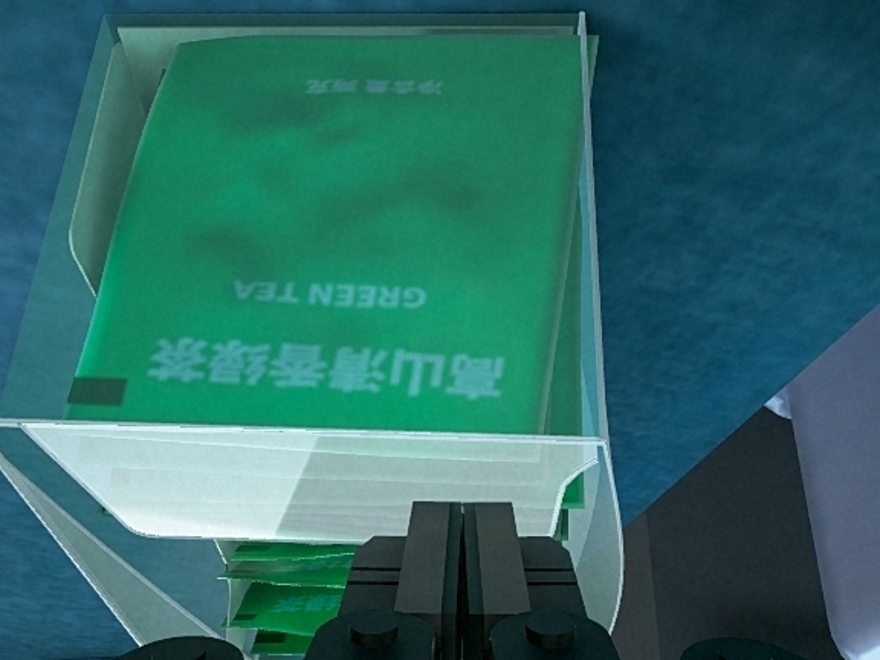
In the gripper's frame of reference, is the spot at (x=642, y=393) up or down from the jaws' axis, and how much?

0.027 m down

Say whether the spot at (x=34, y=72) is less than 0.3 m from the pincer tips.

Yes

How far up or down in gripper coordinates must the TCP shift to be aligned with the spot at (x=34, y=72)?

0.069 m up

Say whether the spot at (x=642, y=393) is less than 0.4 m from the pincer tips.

Yes

